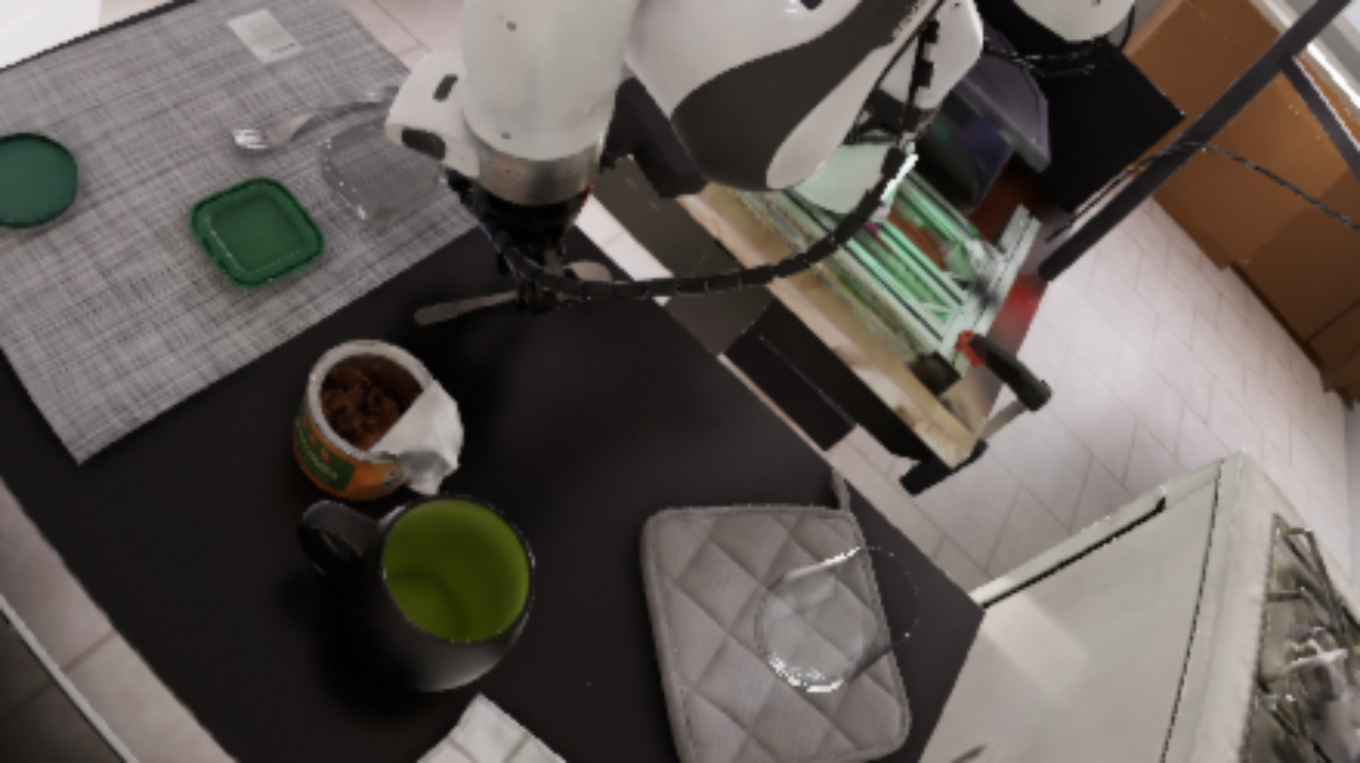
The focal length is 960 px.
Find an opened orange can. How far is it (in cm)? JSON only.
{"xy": [406, 452], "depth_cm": 55.0}
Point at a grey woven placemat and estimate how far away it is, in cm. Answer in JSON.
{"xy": [140, 122], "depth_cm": 68.9}
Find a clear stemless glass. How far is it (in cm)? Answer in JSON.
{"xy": [863, 594], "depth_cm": 64.3}
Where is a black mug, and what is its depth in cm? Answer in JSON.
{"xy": [437, 569], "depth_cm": 57.7}
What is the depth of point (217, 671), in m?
0.490
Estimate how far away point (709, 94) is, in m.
0.461
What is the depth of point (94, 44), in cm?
71.0
